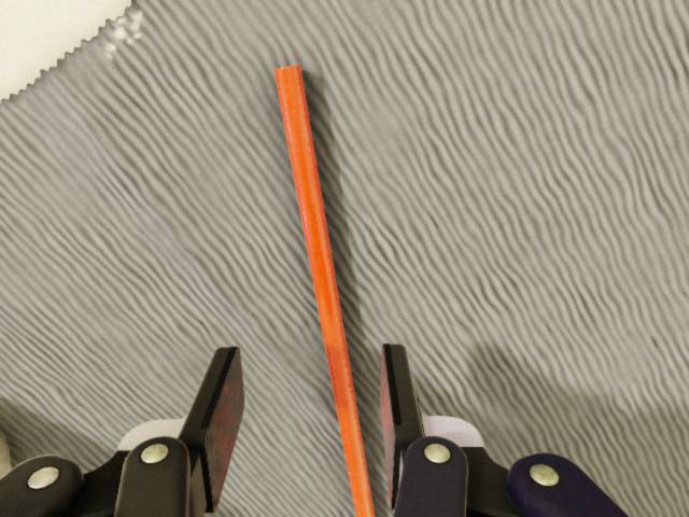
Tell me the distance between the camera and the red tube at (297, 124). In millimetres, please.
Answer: 144 millimetres.
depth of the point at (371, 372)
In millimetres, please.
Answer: 187 millimetres.
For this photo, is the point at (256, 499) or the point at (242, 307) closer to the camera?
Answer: The point at (242, 307).
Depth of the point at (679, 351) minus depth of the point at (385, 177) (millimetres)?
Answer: 25 millimetres.
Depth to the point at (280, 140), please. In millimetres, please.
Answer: 155 millimetres.
